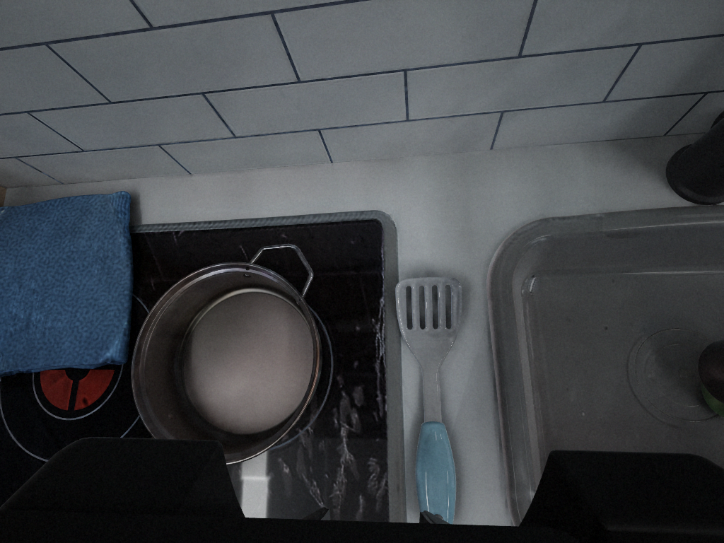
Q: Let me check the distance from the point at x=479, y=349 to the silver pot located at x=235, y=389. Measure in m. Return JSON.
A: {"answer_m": 0.138}
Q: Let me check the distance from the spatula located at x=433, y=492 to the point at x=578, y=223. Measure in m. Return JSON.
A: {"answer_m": 0.161}
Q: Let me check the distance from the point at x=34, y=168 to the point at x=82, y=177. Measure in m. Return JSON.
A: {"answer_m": 0.026}
